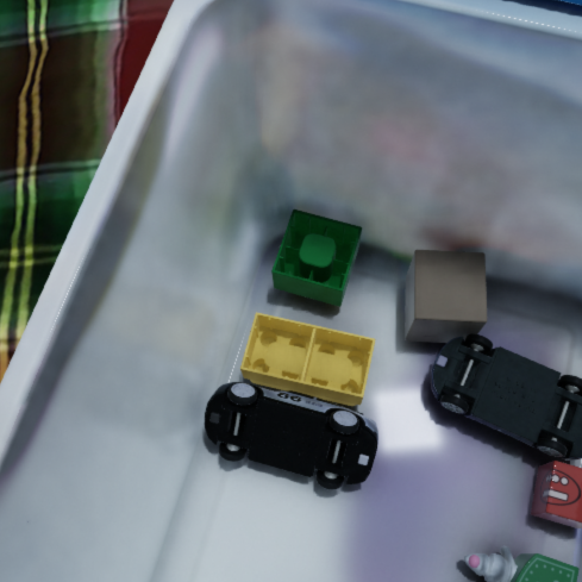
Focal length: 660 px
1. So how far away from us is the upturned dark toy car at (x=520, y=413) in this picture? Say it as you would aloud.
Two hundred twenty-nine millimetres.
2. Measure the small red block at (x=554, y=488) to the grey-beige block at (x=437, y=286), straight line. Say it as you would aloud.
Seventy-eight millimetres.
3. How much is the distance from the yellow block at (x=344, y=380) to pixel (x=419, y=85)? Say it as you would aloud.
One hundred eight millimetres.
